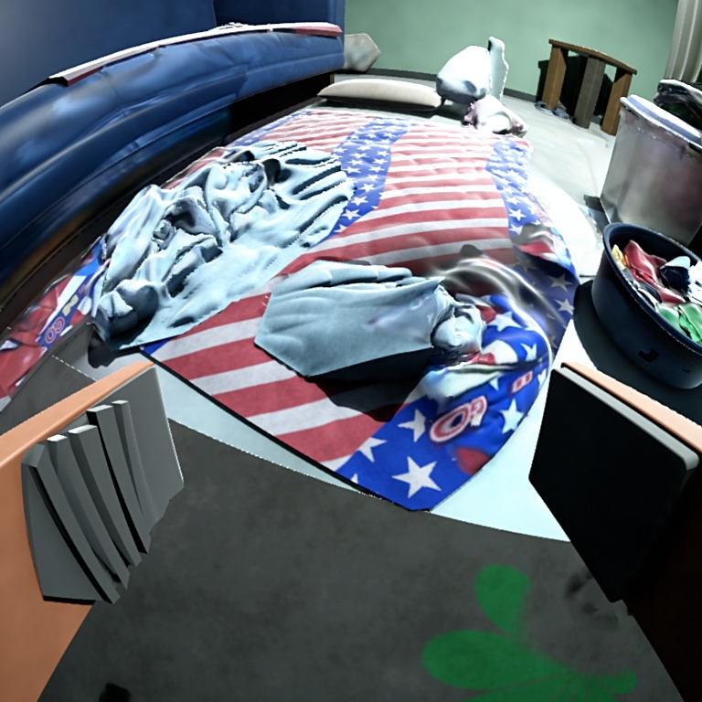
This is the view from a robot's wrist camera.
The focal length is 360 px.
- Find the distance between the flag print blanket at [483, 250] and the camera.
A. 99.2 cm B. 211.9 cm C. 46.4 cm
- C
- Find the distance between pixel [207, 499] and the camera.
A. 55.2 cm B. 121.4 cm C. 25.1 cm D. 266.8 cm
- C
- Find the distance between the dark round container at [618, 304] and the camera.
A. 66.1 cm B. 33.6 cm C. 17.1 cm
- B
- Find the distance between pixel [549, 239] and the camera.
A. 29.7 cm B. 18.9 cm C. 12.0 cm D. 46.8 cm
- D
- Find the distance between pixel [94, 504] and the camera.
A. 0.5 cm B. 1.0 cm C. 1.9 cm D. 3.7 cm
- D
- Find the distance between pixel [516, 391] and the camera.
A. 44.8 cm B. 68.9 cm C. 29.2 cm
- C
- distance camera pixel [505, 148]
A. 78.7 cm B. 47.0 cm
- A
